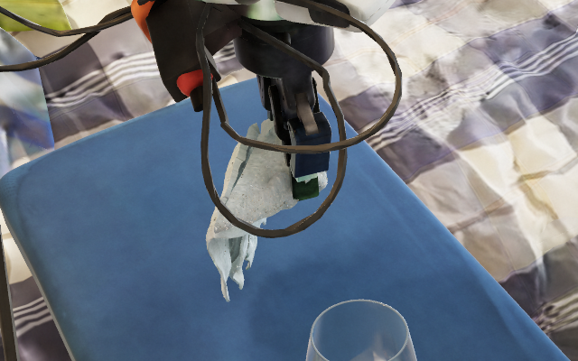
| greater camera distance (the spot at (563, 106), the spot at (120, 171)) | the spot at (563, 106) |
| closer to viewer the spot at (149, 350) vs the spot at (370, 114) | the spot at (149, 350) |
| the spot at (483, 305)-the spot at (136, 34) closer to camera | the spot at (483, 305) |
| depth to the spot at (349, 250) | 3.6 feet |
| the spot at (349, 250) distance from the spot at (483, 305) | 0.4 feet |
